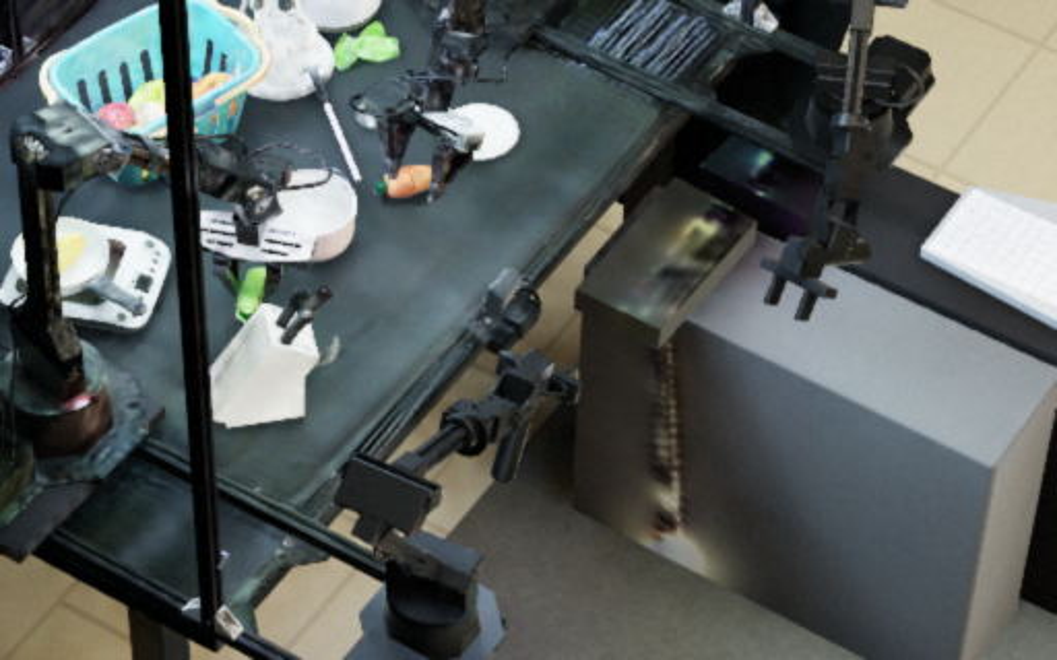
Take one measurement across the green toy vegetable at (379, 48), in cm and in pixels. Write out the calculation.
Actual size ≈ 6.5 cm
Edges: (349, 48), (398, 48)
Apparent size = 398 − 349 = 49 px
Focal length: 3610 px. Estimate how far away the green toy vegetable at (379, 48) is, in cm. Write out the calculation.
Distance = focal length × actual size ÷ apparent size = 3610 × 6.5 ÷ 49 = 478.9 cm
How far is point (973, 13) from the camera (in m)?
5.888
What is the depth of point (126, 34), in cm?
452.8
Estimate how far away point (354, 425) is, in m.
4.247
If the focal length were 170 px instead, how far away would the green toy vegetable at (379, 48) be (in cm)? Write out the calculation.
Distance = focal length × actual size ÷ apparent size = 170 × 6.5 ÷ 49 = 22.6 cm
